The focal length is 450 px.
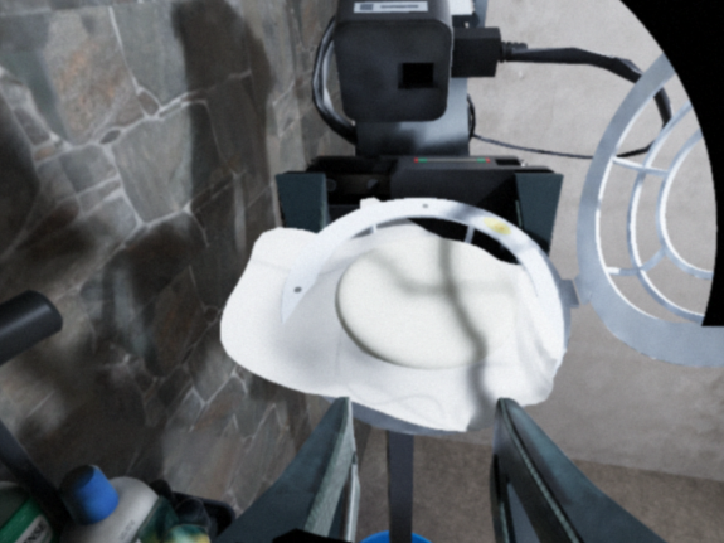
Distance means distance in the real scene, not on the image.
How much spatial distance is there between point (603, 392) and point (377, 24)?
1792 millimetres

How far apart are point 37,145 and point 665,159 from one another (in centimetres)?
131.1

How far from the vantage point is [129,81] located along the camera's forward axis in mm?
490

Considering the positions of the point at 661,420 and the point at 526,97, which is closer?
the point at 526,97

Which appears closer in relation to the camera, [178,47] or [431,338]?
[431,338]

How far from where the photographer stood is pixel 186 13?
56.5 cm

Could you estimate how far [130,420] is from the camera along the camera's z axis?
0.551 m

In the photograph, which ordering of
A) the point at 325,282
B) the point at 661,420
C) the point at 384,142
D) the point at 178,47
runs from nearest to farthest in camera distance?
the point at 325,282 < the point at 384,142 < the point at 178,47 < the point at 661,420

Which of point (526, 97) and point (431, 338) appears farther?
point (526, 97)

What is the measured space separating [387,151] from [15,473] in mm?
378

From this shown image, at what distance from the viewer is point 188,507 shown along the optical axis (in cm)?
51.4

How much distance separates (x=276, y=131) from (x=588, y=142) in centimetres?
83.1

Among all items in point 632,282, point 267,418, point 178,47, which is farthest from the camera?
point 632,282

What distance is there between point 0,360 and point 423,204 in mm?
263

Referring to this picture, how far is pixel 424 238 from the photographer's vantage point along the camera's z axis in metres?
0.148

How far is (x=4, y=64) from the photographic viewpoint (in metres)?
0.369

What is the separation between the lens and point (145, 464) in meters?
0.587

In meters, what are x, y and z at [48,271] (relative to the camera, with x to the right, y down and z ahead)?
(-0.275, -0.001, 0.427)

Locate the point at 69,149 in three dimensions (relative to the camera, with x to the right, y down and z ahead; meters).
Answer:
(-0.263, -0.112, 0.433)

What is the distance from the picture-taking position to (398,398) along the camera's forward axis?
0.112 metres

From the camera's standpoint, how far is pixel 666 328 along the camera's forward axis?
102mm

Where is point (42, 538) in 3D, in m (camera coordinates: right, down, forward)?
(-0.266, 0.223, 0.413)

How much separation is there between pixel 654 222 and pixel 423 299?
4.525ft
